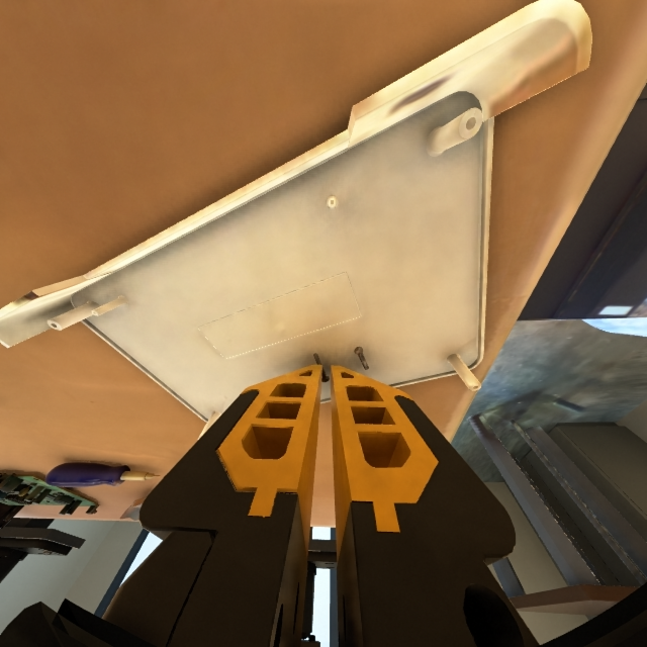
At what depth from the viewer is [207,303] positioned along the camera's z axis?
8.3cm

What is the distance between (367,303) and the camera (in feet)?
0.263

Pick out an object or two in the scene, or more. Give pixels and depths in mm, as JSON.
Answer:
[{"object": "green circuit board", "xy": [19, 485], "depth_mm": 209}, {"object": "white plastic cover", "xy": [279, 275], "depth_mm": 75}, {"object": "side table", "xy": [571, 599], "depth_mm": 772}, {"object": "blue handled screwdriver", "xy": [69, 476], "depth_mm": 170}]

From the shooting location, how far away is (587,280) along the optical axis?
0.457 metres

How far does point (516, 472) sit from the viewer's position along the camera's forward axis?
1.074 m

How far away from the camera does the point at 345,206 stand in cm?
6.2

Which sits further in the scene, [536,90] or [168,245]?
[168,245]

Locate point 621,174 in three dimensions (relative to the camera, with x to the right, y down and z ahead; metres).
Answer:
(0.543, -0.272, 0.353)

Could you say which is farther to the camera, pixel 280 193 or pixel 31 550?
pixel 31 550

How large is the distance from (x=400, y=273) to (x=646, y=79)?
6.9cm

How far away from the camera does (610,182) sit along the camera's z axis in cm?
35.9

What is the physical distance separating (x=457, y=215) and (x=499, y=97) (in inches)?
0.98

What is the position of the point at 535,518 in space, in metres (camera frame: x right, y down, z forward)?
(1.033, 0.949, 0.942)

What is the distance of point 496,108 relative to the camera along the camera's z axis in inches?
1.80

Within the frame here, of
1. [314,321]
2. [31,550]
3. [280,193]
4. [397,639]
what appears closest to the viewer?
[397,639]

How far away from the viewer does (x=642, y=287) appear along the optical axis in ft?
1.513

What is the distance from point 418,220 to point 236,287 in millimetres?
71

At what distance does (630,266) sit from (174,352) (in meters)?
0.853
